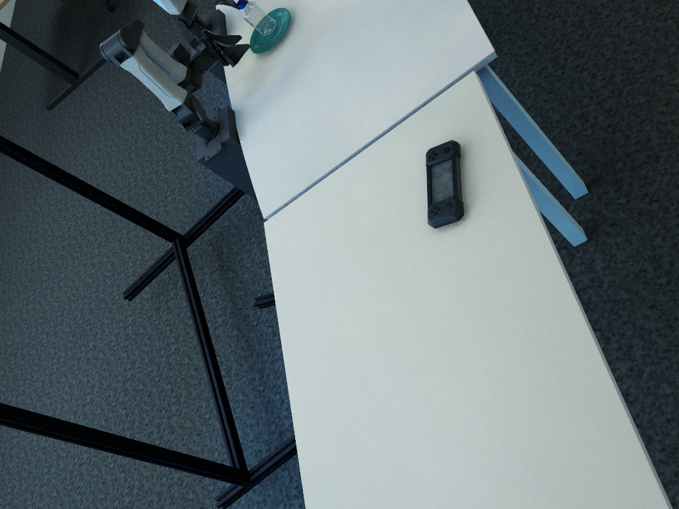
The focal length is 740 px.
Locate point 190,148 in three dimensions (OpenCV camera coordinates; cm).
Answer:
(-77.2, -55.2, 382.1)

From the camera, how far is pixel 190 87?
87.47 inches

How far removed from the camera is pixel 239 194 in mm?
3214

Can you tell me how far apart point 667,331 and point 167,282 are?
7.413 ft

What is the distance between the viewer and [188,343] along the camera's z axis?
3.181m

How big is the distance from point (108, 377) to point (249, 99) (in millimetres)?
1772

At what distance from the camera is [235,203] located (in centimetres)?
338.2

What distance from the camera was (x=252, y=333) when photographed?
2.956 m

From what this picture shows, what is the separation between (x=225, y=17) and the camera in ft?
8.468

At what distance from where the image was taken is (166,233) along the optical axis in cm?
321.2

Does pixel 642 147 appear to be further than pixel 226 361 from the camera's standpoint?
No

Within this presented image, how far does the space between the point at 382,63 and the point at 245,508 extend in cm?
161.6

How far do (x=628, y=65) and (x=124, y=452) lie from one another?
1.961m

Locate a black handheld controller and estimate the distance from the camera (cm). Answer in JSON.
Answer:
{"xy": [445, 169], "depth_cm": 162.7}

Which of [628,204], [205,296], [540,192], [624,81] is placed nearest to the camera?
[540,192]

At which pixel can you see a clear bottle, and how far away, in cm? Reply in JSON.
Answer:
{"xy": [253, 13], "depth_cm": 224.4}

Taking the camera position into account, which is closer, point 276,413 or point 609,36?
point 609,36

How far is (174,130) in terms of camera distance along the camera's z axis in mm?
3999

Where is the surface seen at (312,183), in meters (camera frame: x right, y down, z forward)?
(-0.070, -0.187, 1.927)
